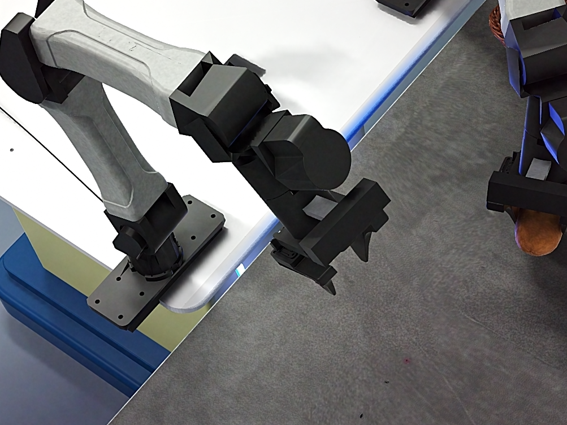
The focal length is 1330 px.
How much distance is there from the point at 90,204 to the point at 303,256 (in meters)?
0.51

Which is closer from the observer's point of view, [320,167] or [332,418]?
[320,167]

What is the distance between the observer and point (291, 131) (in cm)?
121.5

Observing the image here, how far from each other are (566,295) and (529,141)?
0.730ft

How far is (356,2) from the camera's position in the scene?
1.92 metres

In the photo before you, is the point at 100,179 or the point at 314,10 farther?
the point at 314,10

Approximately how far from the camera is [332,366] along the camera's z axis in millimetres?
1587

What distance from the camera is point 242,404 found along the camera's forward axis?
157.4cm

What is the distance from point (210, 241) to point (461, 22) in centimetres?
135.0

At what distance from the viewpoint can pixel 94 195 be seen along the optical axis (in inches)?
69.94

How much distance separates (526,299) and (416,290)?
5.23 inches

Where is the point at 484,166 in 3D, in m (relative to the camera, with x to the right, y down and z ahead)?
(0.261, -0.060, 1.726)

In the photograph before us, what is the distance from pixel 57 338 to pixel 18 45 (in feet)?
3.89

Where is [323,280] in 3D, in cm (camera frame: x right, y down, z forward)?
(3.9, 6.6, 129.6)

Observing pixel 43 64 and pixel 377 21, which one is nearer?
pixel 43 64

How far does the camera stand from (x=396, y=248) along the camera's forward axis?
1.67 m

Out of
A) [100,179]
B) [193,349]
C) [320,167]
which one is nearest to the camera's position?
[320,167]

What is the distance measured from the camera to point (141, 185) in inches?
60.10

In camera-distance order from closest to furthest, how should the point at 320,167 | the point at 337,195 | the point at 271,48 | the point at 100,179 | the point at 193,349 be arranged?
the point at 320,167 → the point at 337,195 → the point at 100,179 → the point at 193,349 → the point at 271,48

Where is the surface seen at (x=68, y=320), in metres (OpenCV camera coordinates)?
(-0.393, 0.198, 2.436)

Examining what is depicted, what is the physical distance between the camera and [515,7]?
1.42 meters

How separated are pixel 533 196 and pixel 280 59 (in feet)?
1.83

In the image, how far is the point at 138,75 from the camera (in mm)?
1273
